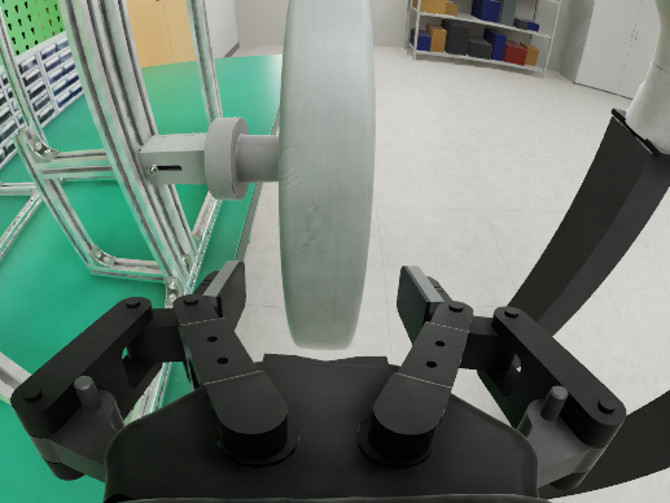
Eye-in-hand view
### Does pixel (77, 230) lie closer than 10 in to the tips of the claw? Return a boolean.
false

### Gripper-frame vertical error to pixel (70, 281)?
down 4.7 in

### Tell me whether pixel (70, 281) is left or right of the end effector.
left

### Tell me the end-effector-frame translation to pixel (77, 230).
left 11.6 in / down 1.5 in / forward 7.6 in

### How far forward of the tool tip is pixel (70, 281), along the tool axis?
8.3 in

